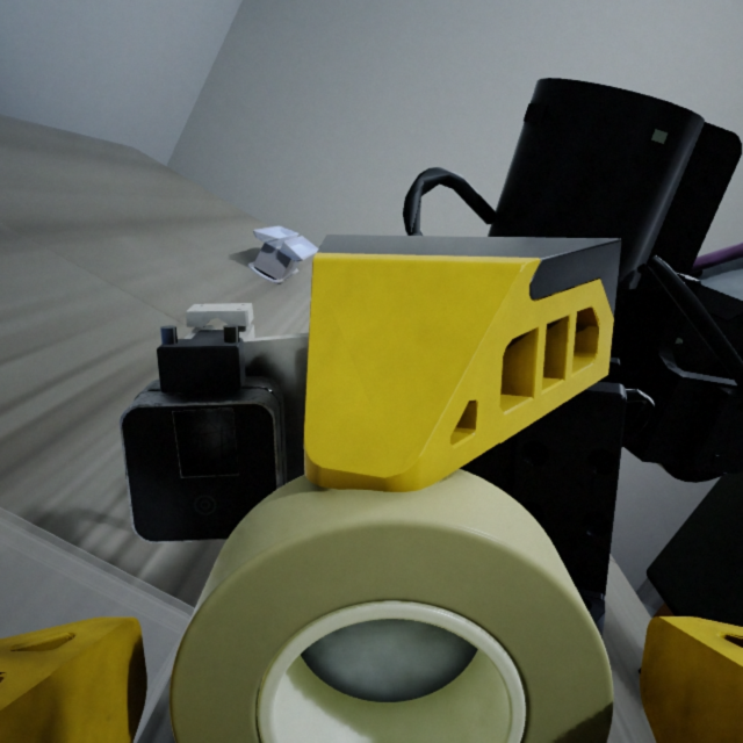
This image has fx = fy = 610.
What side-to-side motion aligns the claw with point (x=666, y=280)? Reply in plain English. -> About 9 cm right.
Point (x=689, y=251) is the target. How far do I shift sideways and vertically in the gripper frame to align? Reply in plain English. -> The gripper should go 11 cm right and 4 cm up.
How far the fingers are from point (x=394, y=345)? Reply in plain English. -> The gap is 4 cm.
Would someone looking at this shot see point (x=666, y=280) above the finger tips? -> Yes.
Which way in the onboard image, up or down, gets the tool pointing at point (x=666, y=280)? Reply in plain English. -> Shift up.
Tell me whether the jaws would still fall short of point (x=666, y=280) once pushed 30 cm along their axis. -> no
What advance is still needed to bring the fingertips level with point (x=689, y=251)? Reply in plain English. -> Roughly 15 cm.
